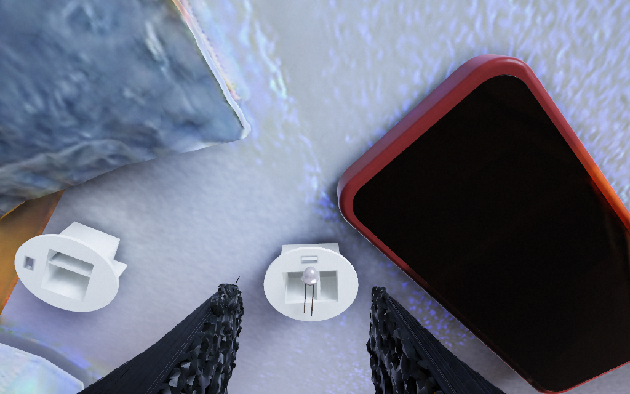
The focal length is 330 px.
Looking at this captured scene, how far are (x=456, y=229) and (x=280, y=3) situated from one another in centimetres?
8.4

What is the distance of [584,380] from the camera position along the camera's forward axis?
136 mm

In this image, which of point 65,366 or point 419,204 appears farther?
point 65,366

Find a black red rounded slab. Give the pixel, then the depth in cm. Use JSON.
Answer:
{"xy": [500, 143], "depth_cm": 9.1}

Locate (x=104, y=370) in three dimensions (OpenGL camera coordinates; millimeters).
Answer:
(-101, -83, -159)

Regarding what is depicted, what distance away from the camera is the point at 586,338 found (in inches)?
4.93

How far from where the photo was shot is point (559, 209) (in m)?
0.100

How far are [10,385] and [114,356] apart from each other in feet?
0.117

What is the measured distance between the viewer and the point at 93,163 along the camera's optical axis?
97 mm

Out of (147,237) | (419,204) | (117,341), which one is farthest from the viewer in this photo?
(117,341)

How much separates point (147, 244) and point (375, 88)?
0.099 m

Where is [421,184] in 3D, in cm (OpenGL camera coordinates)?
(3.1, 0.4, -9.7)

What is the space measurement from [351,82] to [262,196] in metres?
0.048

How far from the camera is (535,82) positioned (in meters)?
0.085

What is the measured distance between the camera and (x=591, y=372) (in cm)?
13.4

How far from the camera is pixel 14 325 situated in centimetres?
14.5

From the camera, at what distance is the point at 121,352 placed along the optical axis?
15.3 cm

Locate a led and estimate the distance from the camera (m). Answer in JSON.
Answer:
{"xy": [311, 277], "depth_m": 0.105}

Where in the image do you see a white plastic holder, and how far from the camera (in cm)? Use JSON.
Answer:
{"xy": [91, 276], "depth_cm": 11.1}

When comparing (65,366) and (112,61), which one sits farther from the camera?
(65,366)
